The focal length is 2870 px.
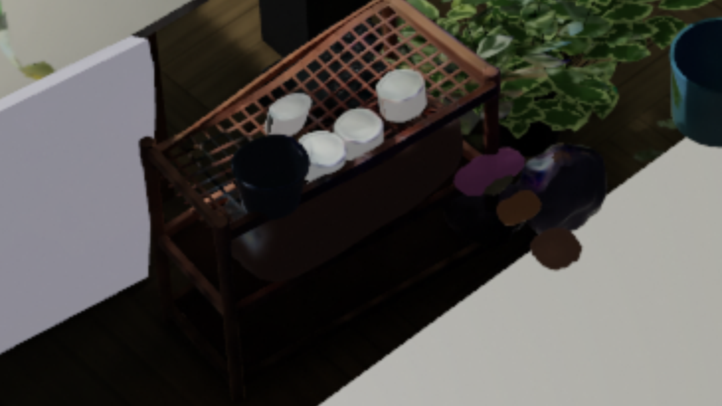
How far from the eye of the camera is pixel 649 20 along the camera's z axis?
397.5 cm

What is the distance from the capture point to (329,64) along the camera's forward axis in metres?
3.65

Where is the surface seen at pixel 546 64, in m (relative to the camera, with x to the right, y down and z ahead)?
(0.244, -0.182, 3.785)

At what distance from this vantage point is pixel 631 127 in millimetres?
4006

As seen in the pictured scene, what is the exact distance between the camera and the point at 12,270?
3613 mm

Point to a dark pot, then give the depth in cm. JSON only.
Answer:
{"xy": [275, 155], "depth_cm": 350.5}

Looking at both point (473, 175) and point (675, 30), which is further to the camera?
point (675, 30)

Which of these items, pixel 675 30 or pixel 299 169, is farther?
pixel 675 30

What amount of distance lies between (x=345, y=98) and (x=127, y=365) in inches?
17.73

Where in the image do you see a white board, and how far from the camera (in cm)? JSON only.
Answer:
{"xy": [76, 216], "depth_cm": 360.2}

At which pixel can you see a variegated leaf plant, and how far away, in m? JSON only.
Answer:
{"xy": [499, 34], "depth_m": 3.805}

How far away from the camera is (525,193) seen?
12.072ft

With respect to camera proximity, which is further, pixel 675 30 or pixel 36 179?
pixel 675 30

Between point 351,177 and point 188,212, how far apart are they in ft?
0.89

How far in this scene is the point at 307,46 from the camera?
11.982 ft

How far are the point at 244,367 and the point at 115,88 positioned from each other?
48.0 centimetres

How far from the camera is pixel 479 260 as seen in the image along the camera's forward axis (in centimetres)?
385.3

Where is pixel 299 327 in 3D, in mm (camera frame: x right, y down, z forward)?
(-80, 163, 3752)

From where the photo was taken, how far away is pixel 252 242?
139.27 inches

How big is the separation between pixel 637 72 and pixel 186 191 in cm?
85.7
